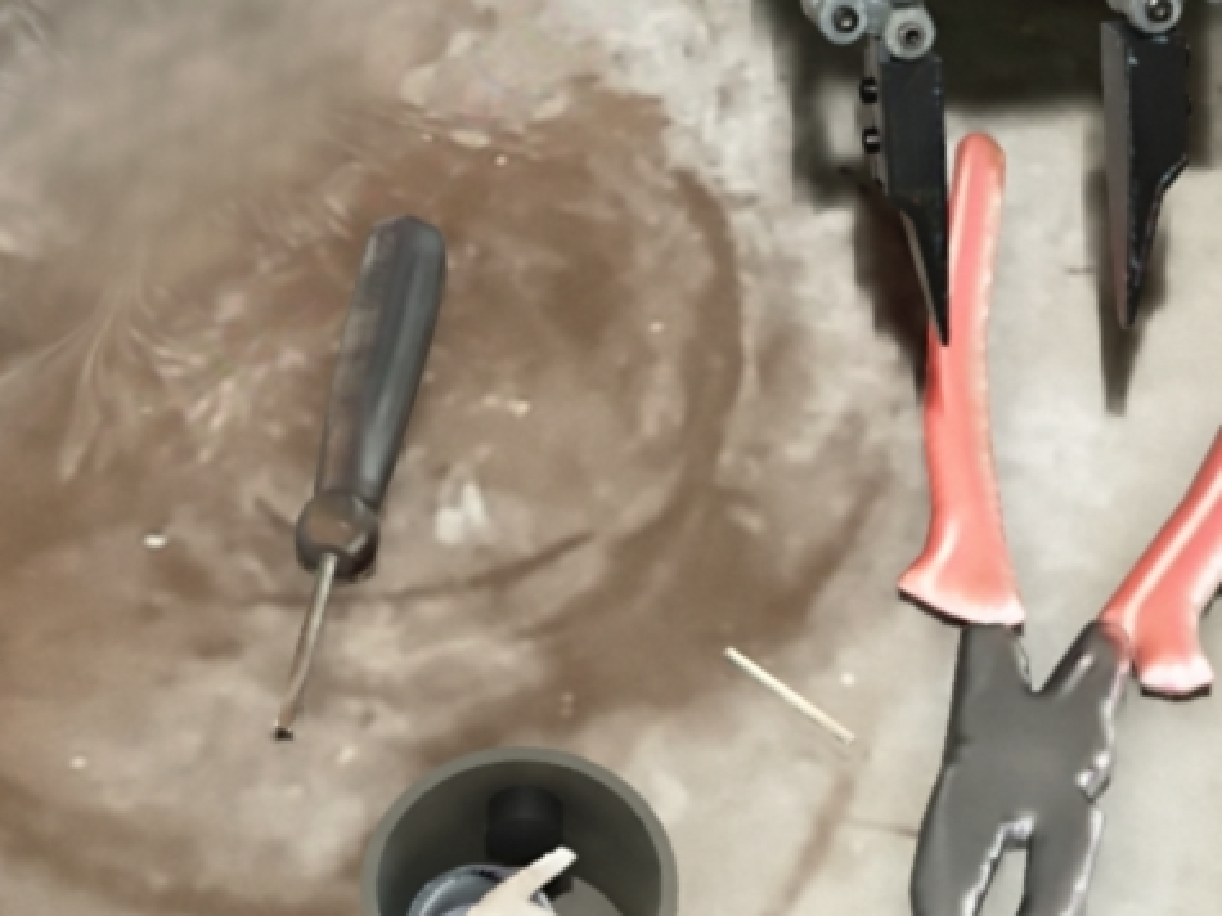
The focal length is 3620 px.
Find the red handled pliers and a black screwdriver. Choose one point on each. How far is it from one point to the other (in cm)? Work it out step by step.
Red handled pliers: pixel (1048, 762), depth ≈ 74.7 cm
Black screwdriver: pixel (364, 454), depth ≈ 79.0 cm
Offset in the image plane ≈ 15.6 cm
Depth offset = 79.0 - 74.7 = 4.3 cm
Distance = sqrt(offset in the image plane^2 + depth offset^2) = sqrt(15.6^2 + 4.3^2) = 16.2 cm
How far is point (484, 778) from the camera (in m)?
0.72
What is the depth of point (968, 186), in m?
0.81
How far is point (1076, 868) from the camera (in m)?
0.73
